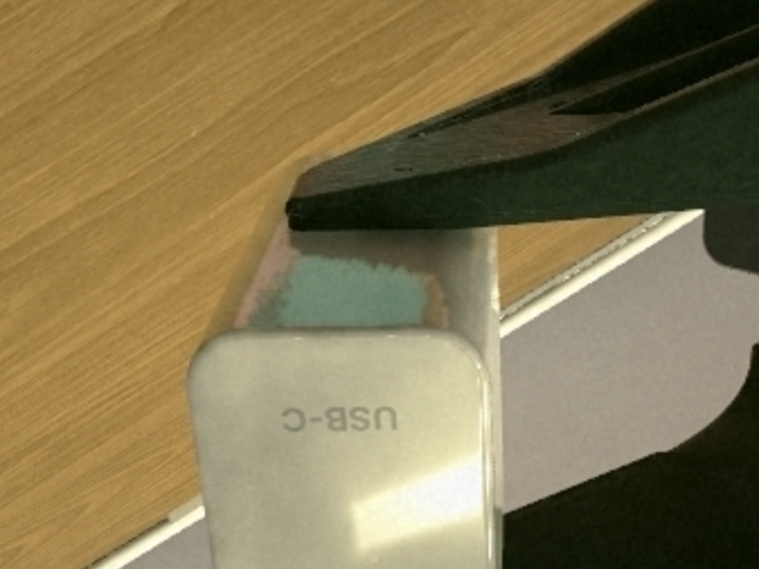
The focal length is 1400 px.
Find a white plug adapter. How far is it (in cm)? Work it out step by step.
Position in the image: (316, 545)
Edges: (198, 468), (502, 460)
Apparent size = √((502 − 198)² + (468 − 460)²) = 304 px
True size ≈ 2.9 cm
Depth = focal length × true size / apparent size = 1400 × 2.9 / 304 = 13.4 cm
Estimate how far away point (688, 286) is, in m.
0.723
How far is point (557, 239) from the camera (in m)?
0.670
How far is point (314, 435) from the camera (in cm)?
13.0
